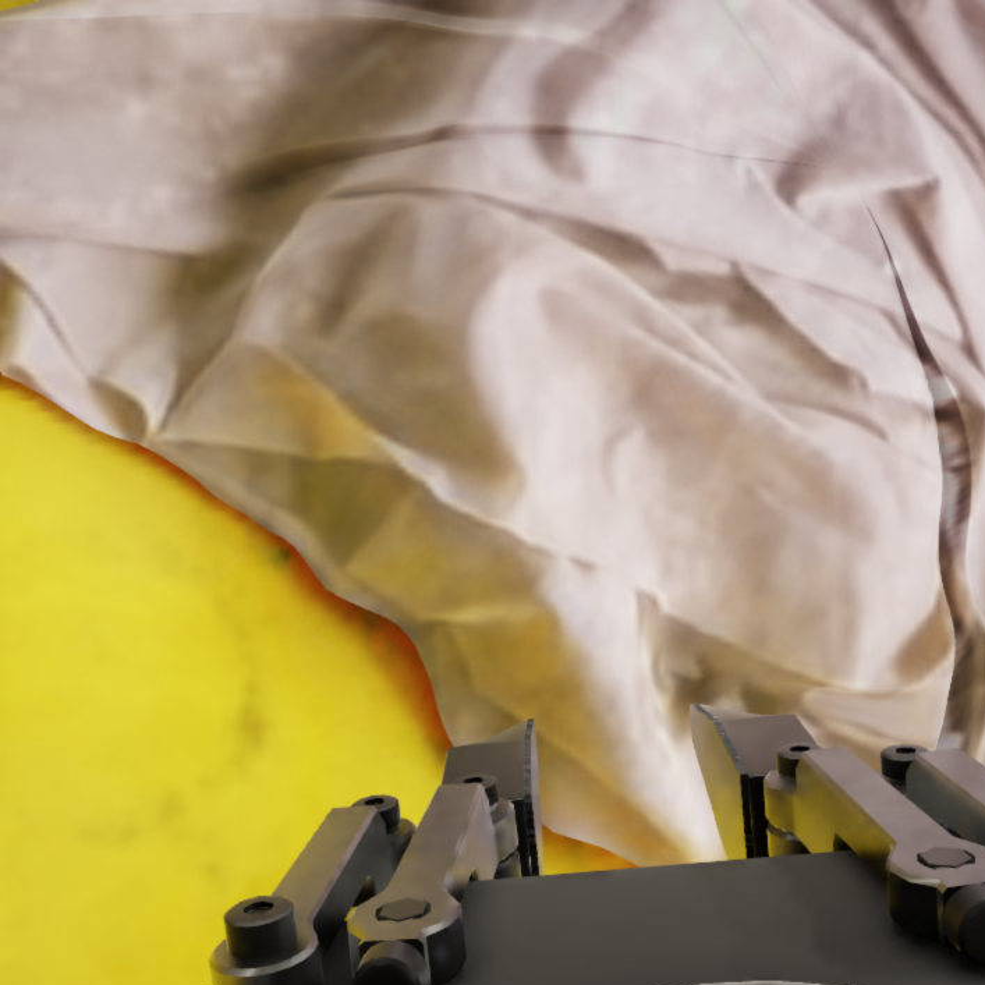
- Sideways distance, fingertips to the surface at (439,174)?
A) right 33 mm
B) left 33 mm
- B)
- How should I move, left or right, to get my gripper in line with the surface at (849,719)?
A) left
B) right
- B)
- Up or down in the image to point at the surface at (439,174)?
A) down
B) up
- B)
- In the direction the gripper is pointing, how far off is the surface at (439,174)?
A) 39 mm
B) 55 mm
- A)
